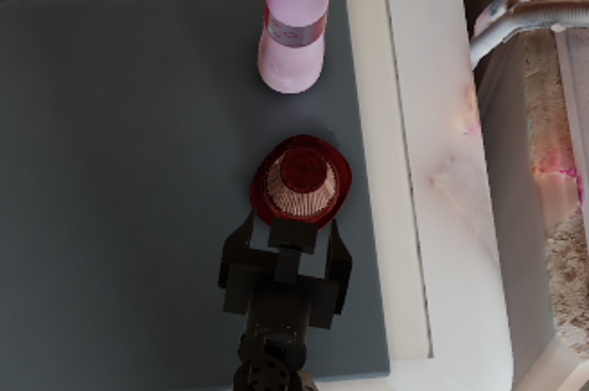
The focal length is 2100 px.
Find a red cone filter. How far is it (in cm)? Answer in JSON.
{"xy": [295, 164], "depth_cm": 207.2}
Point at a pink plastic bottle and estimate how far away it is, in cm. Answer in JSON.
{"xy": [291, 60], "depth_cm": 207.9}
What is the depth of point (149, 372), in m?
2.065
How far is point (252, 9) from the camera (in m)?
2.199
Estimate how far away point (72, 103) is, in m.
2.157
